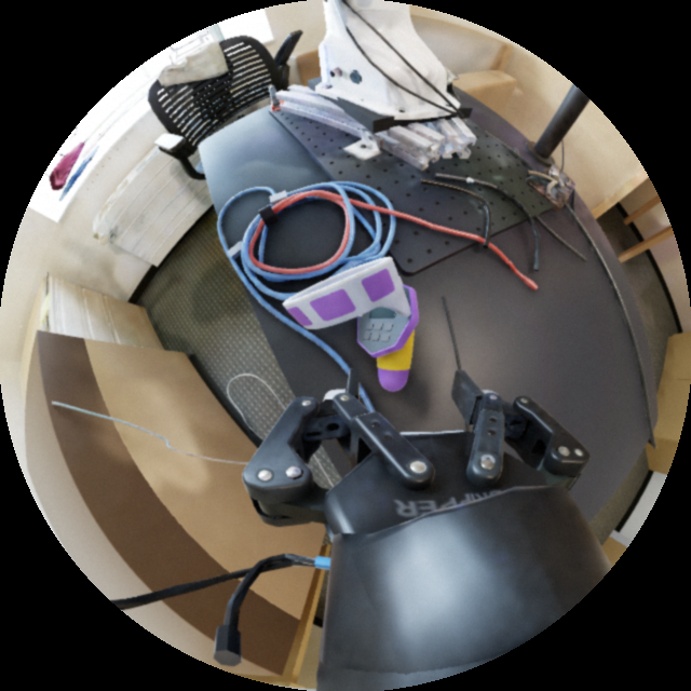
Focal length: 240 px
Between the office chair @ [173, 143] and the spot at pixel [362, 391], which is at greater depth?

the office chair @ [173, 143]

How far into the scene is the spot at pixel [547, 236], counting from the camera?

231 mm

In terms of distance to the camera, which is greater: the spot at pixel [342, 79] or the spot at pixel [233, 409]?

the spot at pixel [233, 409]

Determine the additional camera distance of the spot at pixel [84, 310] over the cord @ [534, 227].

350 mm

